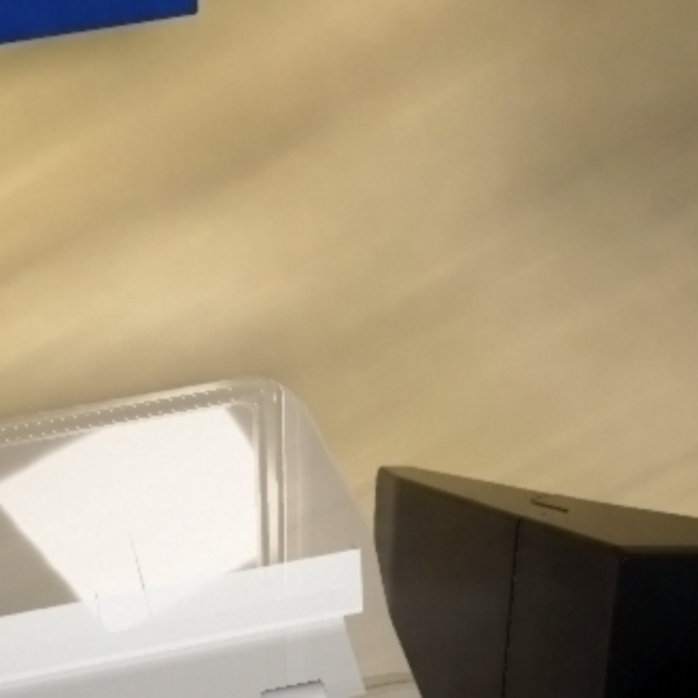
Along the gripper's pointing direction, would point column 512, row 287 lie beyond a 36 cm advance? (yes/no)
no
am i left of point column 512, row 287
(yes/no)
yes
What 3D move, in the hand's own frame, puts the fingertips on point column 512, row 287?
right: 10.2 cm / down: 4.0 cm / forward: 21.2 cm
